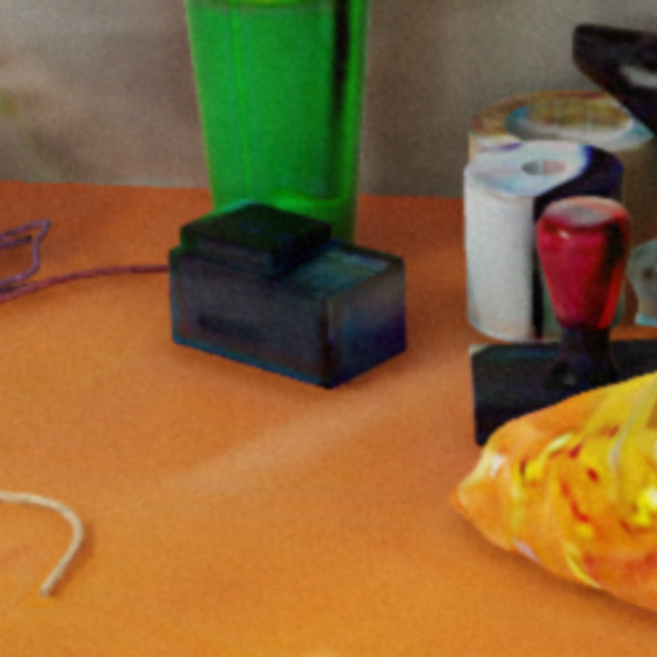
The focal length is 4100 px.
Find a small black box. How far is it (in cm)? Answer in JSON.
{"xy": [255, 284], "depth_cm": 142.0}
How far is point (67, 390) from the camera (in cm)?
143.0
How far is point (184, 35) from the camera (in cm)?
157.2
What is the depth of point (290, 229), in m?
1.434
